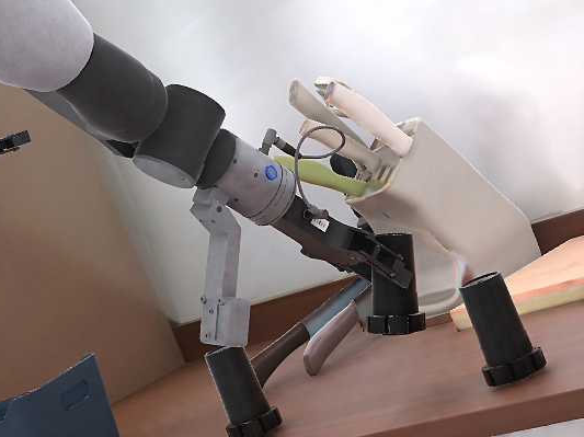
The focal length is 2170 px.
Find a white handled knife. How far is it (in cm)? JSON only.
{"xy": [371, 117], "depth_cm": 232.2}
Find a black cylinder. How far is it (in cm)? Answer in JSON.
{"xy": [483, 299], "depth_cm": 189.3}
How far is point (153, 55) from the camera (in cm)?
281.6
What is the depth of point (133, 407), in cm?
271.1
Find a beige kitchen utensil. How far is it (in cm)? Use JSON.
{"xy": [369, 157], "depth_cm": 236.6}
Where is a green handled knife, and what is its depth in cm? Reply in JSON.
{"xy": [311, 176], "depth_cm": 231.9}
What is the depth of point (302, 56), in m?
2.652
